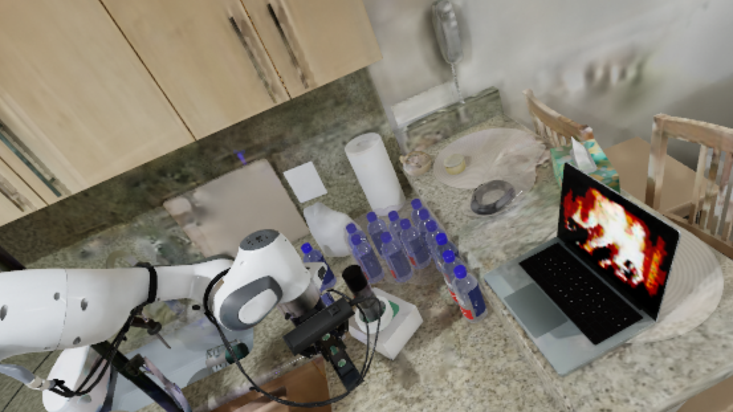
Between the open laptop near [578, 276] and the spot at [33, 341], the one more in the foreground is the spot at [33, 341].
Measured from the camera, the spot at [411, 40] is 152.5 centimeters away.
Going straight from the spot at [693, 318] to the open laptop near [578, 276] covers 22.6 centimeters.
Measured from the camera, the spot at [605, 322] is 84.4 centimeters away.
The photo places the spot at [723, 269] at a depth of 84.3 centimeters.
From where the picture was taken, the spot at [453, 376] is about 103.1 centimeters away.
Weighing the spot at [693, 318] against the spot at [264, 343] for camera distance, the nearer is the spot at [693, 318].
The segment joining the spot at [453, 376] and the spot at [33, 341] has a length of 80.2 centimeters.
